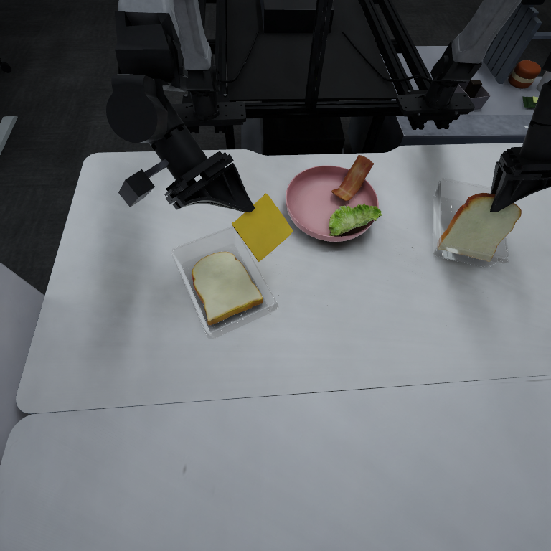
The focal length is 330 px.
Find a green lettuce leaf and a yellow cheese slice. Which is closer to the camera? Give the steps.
Green lettuce leaf: at (356, 214), depth ≈ 73.0 cm
Yellow cheese slice: at (272, 225), depth ≈ 56.0 cm
Comparison: 56.0 < 73.0
Closer to the camera: yellow cheese slice
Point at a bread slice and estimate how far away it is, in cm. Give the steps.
Position in the image: (227, 284)
Endpoints: (198, 295), (248, 273)
Apparent size = √((248 - 198)² + (295 - 273)²) = 55 px
Actual size ≈ 10.3 cm
Depth = focal length · actual size / apparent size = 330 · 10.3 / 55 = 61.8 cm
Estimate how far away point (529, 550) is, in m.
0.47
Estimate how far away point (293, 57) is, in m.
1.05
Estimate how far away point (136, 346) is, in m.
0.59
